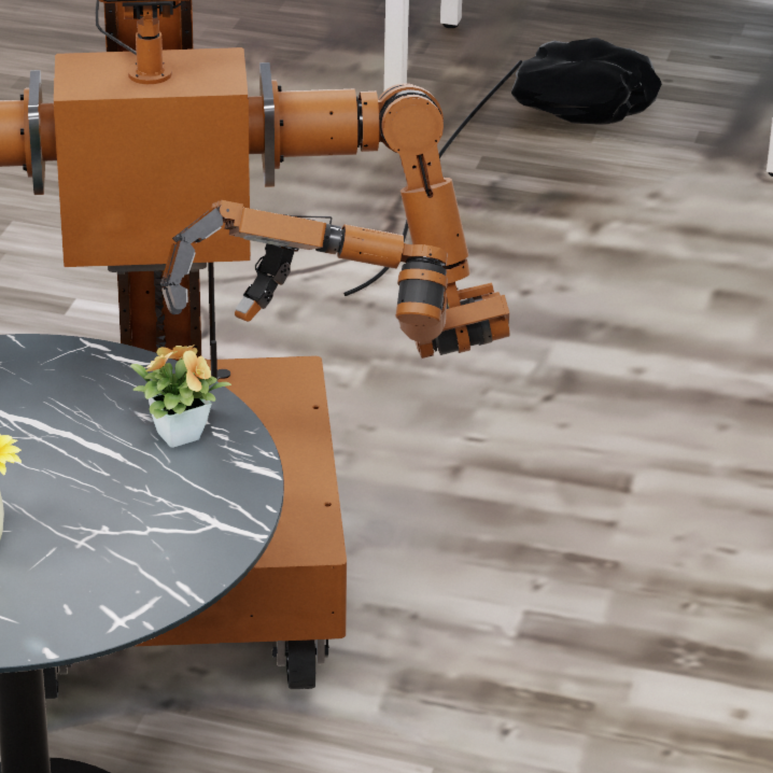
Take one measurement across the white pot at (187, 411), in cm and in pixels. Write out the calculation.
Physical size ≈ 13.3 cm
Opposite edges: (159, 347), (204, 426)
Apparent size = √((204 - 159)² + (426 - 347)²) = 91 px
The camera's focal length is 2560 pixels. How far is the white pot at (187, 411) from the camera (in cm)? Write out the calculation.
Depth = focal length × physical size / apparent size = 2560 × 13.3 / 91 = 374.2 cm
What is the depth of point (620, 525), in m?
4.74
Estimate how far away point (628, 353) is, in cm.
521.8
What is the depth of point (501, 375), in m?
5.16
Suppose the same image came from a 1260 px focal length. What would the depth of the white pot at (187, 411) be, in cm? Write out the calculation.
Depth = focal length × physical size / apparent size = 1260 × 13.3 / 91 = 184.2 cm
